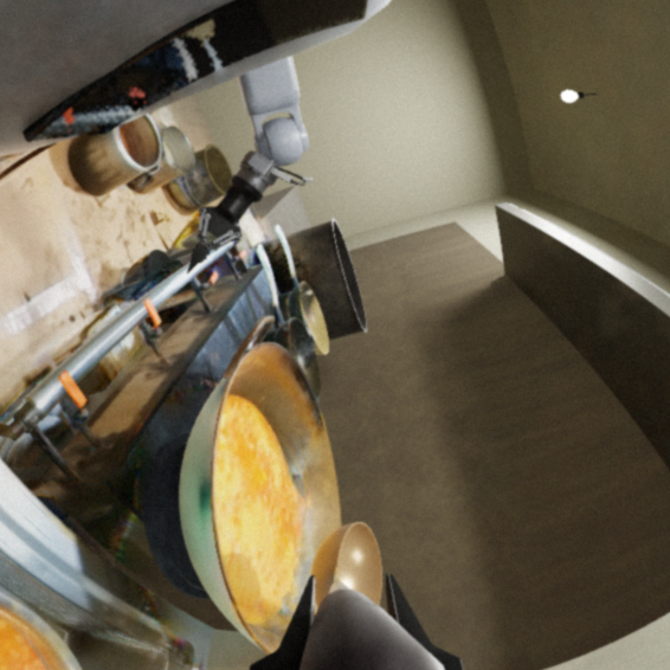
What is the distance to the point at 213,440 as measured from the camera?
335 millimetres

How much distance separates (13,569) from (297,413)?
578mm

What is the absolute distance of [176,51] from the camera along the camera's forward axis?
89mm

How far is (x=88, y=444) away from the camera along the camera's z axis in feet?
1.54

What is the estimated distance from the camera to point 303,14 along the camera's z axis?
0.313ft

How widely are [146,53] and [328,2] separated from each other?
0.07 m

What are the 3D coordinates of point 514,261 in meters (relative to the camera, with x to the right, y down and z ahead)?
(0.894, -0.362, 1.641)

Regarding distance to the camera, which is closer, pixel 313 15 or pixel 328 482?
pixel 313 15

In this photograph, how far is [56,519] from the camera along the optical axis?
0.29m

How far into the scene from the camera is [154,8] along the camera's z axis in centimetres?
5.9

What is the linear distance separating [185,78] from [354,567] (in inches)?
20.37

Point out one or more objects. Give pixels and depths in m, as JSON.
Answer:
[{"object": "long metal rod", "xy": [52, 395], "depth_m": 0.376}, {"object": "large wok", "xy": [232, 459], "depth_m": 0.520}, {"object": "pan", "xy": [320, 340], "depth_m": 1.259}]

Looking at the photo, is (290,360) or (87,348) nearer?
(87,348)

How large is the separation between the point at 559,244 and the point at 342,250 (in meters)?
0.97

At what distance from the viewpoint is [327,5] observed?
92 millimetres

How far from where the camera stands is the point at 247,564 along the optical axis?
1.547ft

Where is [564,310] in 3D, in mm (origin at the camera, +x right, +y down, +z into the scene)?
(889, -87, 1223)
